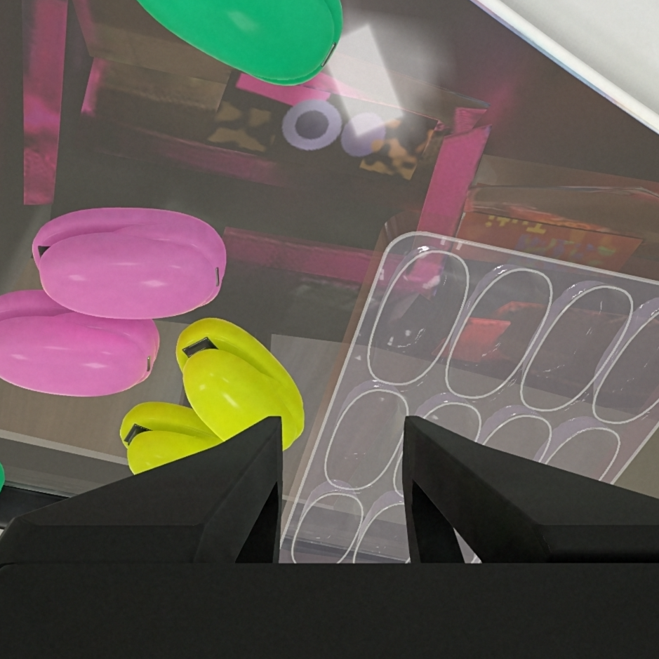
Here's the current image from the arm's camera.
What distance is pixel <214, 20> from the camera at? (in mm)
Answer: 161
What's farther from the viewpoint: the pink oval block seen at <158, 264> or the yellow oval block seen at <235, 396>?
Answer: yellow oval block
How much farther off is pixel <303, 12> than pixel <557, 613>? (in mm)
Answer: 106
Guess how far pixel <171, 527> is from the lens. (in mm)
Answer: 64
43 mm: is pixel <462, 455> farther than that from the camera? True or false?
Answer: True
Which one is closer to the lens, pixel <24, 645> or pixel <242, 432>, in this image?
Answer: pixel <24, 645>
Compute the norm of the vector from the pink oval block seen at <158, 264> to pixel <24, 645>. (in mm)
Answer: 161
